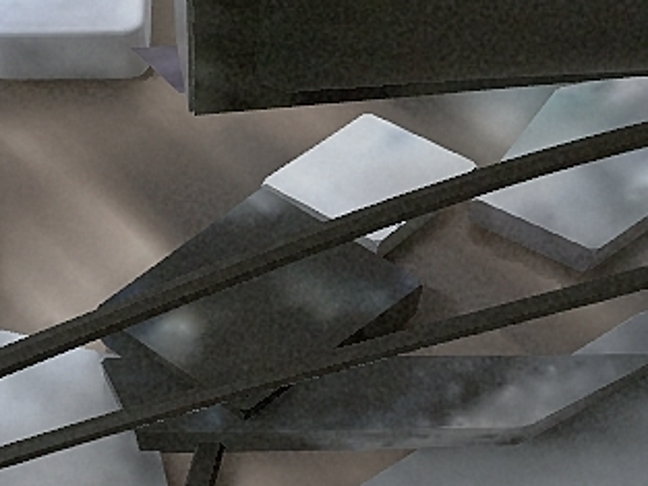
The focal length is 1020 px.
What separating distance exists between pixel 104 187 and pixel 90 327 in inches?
6.97

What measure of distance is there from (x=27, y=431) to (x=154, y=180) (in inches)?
4.24

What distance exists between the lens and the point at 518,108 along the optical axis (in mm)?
411

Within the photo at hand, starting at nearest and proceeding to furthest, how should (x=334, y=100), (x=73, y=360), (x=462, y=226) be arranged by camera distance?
(x=334, y=100), (x=73, y=360), (x=462, y=226)

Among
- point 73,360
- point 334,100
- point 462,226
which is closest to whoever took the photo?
point 334,100

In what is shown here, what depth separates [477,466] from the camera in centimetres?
31.8

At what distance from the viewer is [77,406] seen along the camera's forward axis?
12.69 inches

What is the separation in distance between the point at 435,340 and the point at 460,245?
0.345 feet

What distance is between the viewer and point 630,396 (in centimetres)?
33.5

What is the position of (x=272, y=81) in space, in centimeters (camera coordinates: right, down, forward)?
(-1.2, -3.8, 23.8)

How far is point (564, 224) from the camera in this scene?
0.360m

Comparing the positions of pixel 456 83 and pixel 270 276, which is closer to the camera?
pixel 456 83

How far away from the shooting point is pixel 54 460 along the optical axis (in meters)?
0.311

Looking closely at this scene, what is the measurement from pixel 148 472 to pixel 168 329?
0.143 ft

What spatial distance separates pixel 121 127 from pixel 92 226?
0.159 ft

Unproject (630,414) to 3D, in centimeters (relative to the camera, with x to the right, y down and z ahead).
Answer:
(9.9, 5.5, 33.1)

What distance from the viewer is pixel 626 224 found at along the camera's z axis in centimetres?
36.1

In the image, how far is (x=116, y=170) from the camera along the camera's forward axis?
1.255ft

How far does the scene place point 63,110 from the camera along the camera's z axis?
399mm

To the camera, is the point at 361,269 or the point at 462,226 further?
the point at 462,226

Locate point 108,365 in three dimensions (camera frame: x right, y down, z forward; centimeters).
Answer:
(-6.7, 3.8, 31.6)

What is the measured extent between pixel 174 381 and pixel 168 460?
0.025m
